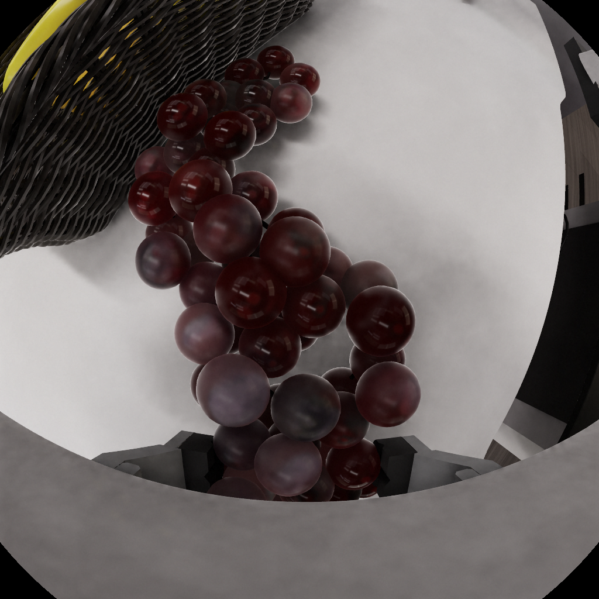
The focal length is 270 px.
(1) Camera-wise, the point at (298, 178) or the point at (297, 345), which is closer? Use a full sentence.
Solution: Between the point at (298, 178) and the point at (297, 345), the one more in the foreground is the point at (297, 345).
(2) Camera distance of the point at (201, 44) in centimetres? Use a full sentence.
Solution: The picture puts the point at (201, 44) at a depth of 7.4 cm.
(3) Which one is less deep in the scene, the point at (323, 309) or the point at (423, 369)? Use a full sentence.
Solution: The point at (323, 309) and the point at (423, 369) differ in depth, and the closer of them is the point at (323, 309).
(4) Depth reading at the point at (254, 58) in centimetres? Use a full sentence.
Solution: In camera coordinates, the point at (254, 58) has a depth of 11.7 cm.
